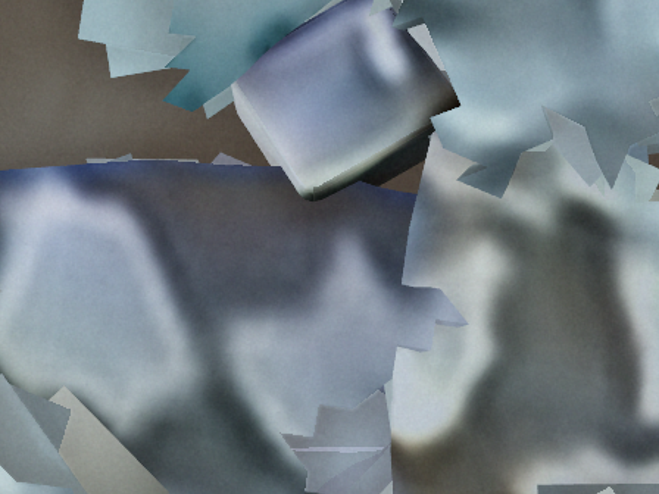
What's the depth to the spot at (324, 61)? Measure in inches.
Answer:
about 8.5 inches
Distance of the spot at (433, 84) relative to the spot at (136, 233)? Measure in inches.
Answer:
about 1.6 inches
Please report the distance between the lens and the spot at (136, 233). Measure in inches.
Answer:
about 8.7 inches
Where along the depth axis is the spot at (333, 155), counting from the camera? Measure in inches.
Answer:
about 8.4 inches
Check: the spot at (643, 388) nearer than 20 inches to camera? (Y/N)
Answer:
Y
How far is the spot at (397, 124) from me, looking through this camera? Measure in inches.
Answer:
about 8.5 inches
